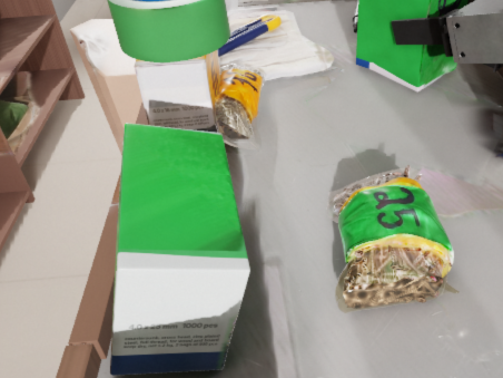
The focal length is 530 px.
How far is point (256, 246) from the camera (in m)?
0.416
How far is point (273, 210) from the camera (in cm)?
44.8
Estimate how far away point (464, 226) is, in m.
0.421
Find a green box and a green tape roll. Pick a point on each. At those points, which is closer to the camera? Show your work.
Green box: pixel (159, 200), depth: about 30.7 cm
Green tape roll: pixel (159, 13), depth: about 44.2 cm
Compare the depths: 30.7 < 44.2
Closer to the camera: green box
